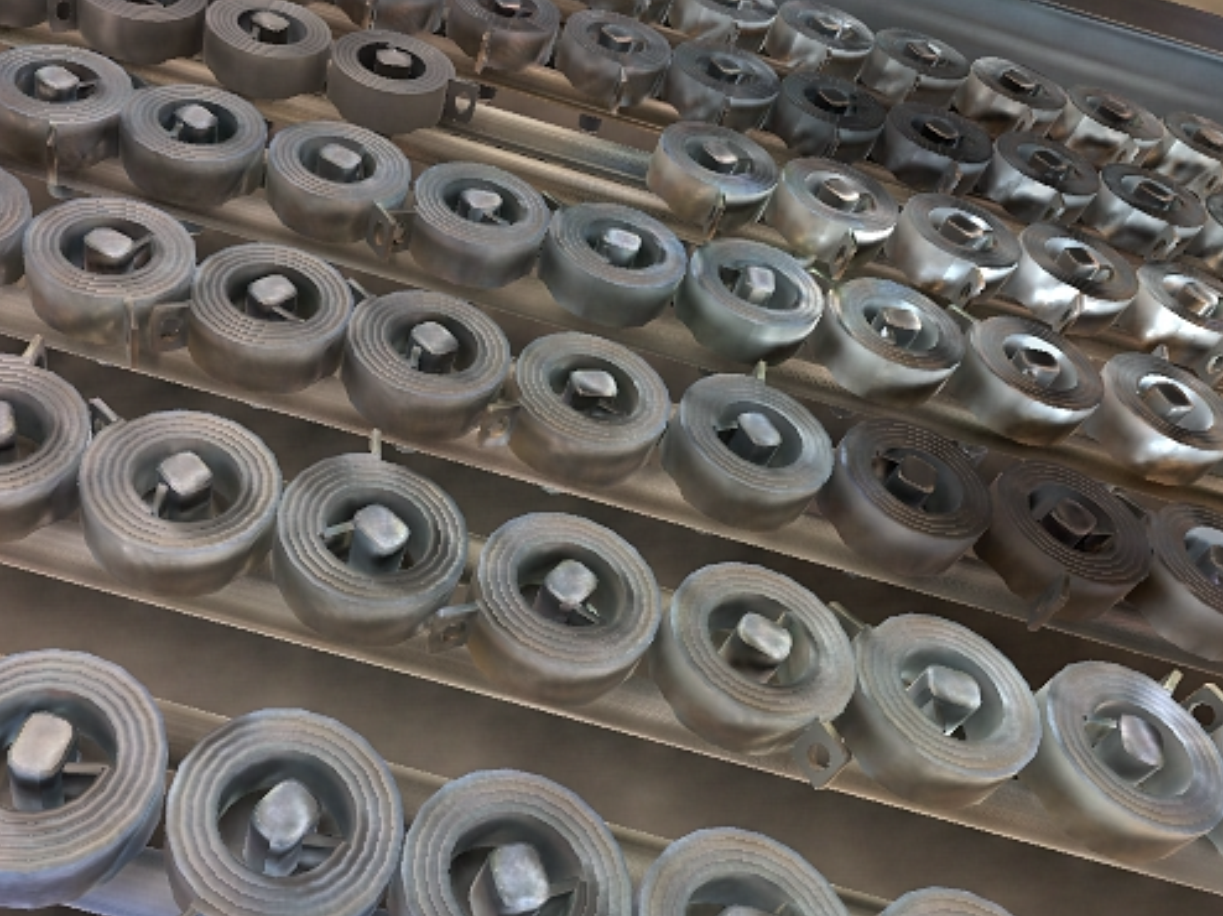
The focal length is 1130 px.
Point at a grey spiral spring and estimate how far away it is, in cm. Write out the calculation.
Position in the image: (380, 82)
Edges: (329, 70), (477, 100)
Span in the image = √((477 - 329)² + (100 - 70)²) = 151 px
Real span ≈ 2.6 cm
Depth = focal length · real span / span in the image = 1130 · 2.6 / 151 = 19.5 cm
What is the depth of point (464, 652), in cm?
12.4
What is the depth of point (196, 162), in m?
0.16
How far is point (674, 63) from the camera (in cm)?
21.5
